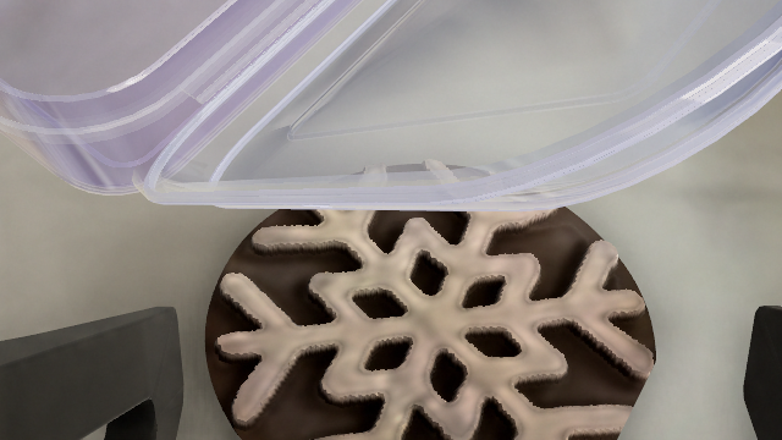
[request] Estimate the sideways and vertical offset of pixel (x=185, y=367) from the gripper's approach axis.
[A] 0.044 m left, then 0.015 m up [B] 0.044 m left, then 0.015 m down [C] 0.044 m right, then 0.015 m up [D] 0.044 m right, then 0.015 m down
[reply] [B] 0.044 m left, then 0.015 m down
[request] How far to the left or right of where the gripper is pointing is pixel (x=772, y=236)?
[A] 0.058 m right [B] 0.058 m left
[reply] [A] 0.058 m right
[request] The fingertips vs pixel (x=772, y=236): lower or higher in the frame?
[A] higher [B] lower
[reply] [B] lower
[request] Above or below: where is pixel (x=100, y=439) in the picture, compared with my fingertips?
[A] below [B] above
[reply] [A] below
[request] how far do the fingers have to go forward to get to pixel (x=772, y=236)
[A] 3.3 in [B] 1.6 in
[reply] [B] 1.6 in
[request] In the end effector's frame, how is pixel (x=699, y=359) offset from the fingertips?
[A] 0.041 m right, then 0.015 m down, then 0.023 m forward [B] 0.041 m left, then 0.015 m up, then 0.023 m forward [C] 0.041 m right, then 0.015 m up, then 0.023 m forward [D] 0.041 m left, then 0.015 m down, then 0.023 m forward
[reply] [A] 0.041 m right, then 0.015 m down, then 0.023 m forward
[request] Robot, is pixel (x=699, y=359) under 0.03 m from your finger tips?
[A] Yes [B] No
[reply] [B] No
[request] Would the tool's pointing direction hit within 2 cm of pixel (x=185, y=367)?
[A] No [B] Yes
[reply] [A] No
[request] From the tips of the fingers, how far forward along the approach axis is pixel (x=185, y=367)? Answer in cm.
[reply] 2.0 cm
